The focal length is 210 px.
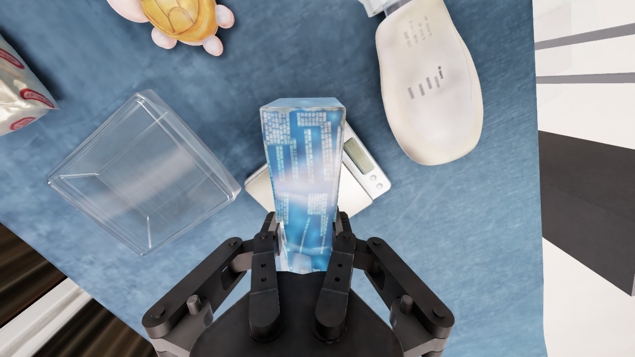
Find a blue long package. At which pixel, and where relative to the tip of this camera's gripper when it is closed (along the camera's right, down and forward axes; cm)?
(311, 193), offset (0.4, -2.3, -3.3)

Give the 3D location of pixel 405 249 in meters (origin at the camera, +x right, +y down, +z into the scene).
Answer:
(0.112, 0.091, 0.274)

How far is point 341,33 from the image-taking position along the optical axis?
18.1 centimetres

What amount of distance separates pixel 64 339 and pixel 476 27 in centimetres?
67.0

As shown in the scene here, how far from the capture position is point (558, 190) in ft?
1.159

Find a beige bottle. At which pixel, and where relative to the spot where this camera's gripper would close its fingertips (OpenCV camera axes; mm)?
(430, 44), offset (84, -124, -36)

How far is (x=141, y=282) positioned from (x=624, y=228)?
65.5cm

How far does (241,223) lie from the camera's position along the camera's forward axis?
0.257 metres

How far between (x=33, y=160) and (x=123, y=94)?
0.440 feet

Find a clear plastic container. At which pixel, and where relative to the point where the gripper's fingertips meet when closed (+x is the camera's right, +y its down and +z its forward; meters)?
[164,161], offset (-0.130, -0.049, 0.013)

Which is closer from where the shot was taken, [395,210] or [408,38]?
[408,38]

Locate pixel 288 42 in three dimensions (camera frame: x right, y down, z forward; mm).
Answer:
(-25, -116, 183)

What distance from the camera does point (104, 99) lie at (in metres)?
0.201

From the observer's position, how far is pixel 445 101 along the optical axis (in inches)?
6.14

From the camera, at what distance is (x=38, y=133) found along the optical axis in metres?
0.214

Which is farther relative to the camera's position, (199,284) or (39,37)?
(39,37)

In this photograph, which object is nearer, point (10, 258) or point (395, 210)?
point (395, 210)

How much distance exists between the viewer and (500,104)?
0.204 meters

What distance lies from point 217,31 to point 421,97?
0.175m

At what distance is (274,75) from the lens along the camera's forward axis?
19.3 cm
